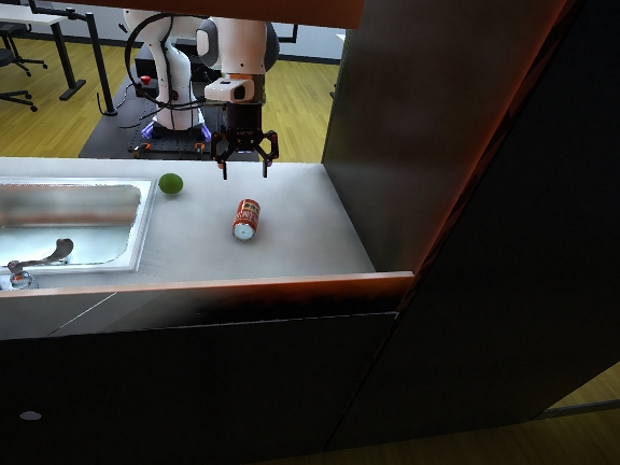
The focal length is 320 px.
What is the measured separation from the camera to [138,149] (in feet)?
3.281

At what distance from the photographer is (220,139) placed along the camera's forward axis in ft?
2.185

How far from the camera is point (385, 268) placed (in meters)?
0.717

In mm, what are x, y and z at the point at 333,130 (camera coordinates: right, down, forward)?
(66, -316, 1019)

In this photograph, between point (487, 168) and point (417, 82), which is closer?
point (487, 168)

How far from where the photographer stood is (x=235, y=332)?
603mm

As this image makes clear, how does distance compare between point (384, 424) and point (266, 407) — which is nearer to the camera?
point (266, 407)

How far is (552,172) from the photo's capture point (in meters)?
0.509

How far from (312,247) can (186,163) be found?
512mm

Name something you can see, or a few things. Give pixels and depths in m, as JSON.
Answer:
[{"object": "red can", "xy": [244, 223], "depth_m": 0.729}]

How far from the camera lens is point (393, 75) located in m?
0.674

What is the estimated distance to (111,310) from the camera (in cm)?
49.7

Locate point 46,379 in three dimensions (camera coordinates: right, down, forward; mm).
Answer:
(-505, 281, 575)

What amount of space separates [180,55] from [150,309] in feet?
2.872

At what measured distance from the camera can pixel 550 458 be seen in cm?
138.5

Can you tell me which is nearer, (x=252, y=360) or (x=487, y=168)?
(x=487, y=168)

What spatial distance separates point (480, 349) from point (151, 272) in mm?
822

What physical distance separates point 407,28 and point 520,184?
0.353 metres
